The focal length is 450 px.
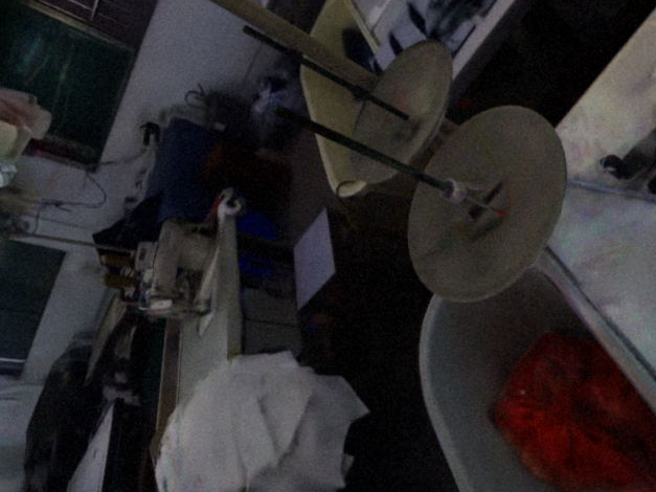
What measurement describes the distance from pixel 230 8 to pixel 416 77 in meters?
0.160

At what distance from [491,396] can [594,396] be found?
6.92 inches

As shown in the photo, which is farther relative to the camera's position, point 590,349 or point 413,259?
point 590,349

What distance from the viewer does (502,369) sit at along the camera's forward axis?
79.9 centimetres

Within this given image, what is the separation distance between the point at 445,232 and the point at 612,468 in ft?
1.870

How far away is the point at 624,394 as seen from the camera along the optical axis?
0.640 metres

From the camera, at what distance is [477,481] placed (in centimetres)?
65.1

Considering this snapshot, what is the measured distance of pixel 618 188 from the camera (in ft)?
1.661

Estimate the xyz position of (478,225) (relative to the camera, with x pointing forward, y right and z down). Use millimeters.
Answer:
(274, 98, -13)

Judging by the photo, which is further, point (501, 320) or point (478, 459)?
point (501, 320)

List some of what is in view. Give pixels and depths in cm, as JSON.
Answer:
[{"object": "red plastic bag", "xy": [574, 442], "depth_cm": 65.5}, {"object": "thread stand", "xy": [484, 239], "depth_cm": 26.7}]

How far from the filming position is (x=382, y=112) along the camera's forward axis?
15.91 inches

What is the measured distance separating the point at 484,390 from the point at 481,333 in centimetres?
9.8

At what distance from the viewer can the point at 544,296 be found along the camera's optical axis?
72.9 cm

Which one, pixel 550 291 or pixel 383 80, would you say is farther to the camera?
pixel 550 291

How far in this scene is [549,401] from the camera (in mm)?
685

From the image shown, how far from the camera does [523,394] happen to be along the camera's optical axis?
0.715 metres

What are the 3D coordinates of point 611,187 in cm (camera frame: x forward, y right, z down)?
(51.5, 36.0, -7.3)
